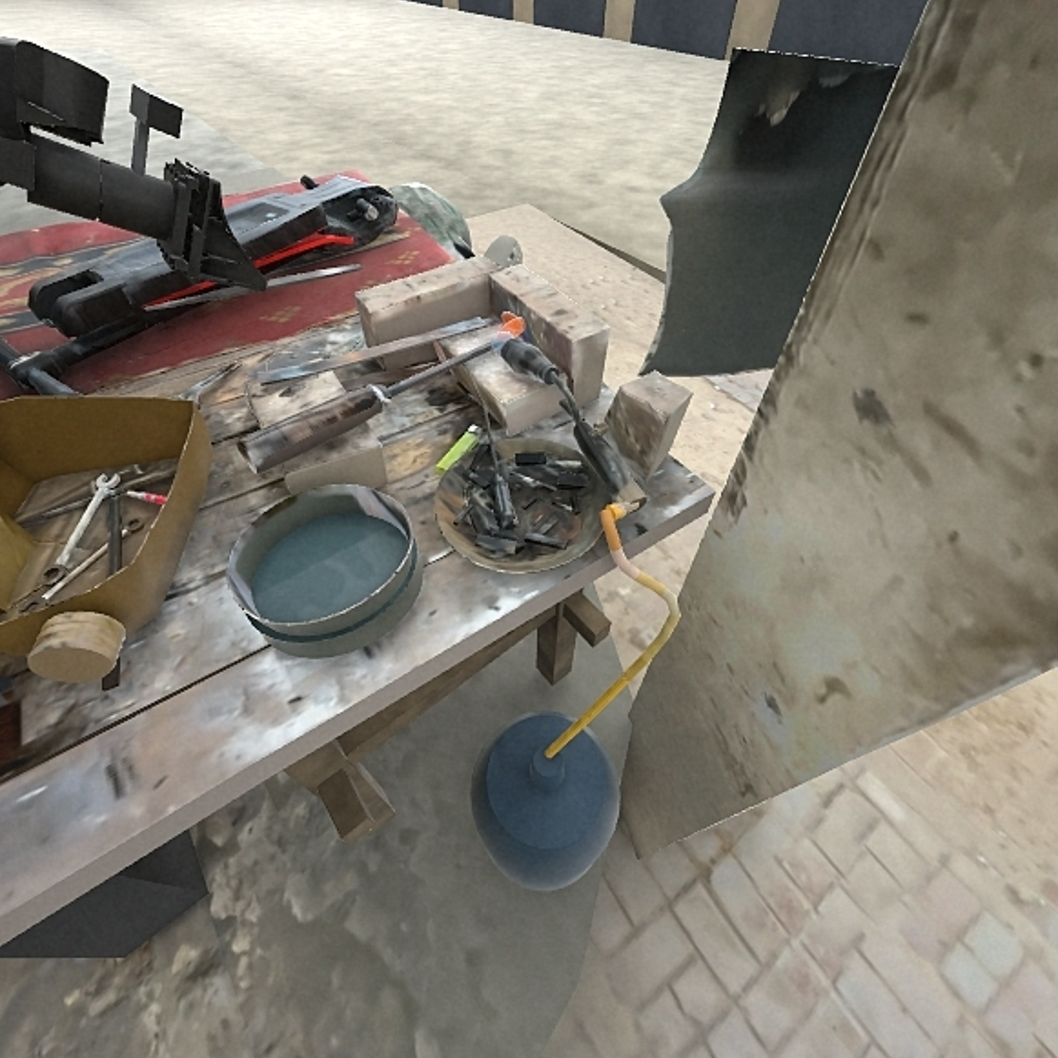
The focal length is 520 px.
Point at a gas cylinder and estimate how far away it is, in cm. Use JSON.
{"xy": [552, 813], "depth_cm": 74.0}
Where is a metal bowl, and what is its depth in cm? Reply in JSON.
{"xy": [590, 525], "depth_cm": 52.0}
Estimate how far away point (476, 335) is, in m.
0.70
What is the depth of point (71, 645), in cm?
36.9
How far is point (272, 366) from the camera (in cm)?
74.2
